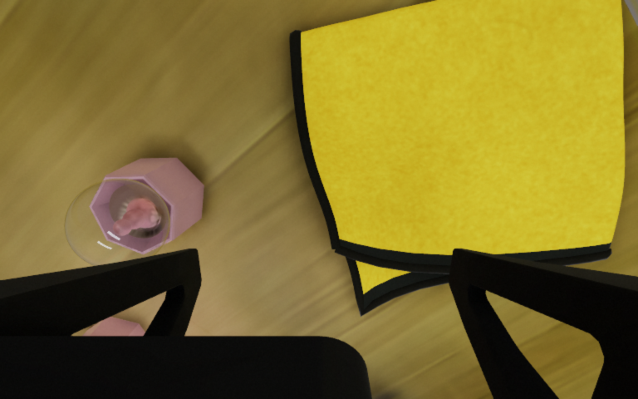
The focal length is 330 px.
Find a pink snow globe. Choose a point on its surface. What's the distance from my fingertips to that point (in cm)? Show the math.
Where the fingertips would meet: pixel (325, 265), depth ≈ 12.0 cm
Pink snow globe: pixel (126, 206), depth ≈ 14.6 cm
Ahead = object depth - fingertip depth = 14.6 - 12.0 = 2.6 cm
Right of the fingertips ≈ -8.6 cm
Down from the fingertips ≈ -2.0 cm
Straight-line distance = √(ahead² + right² + down²) = √(2.6² + (-8.6)² + (-2.0)²) = 9.2 cm
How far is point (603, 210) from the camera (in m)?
0.178
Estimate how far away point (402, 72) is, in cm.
16.0
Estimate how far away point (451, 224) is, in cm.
18.5
